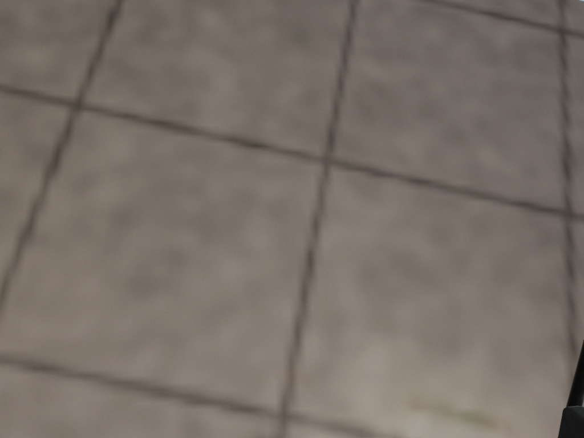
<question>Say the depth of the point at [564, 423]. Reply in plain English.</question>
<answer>It's roughly 4.2 inches from the lens.</answer>
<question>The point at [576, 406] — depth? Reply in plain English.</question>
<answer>Roughly 4.1 inches from the viewpoint.</answer>
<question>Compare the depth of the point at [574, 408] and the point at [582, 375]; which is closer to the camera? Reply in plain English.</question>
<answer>The point at [574, 408], by the look of it.</answer>
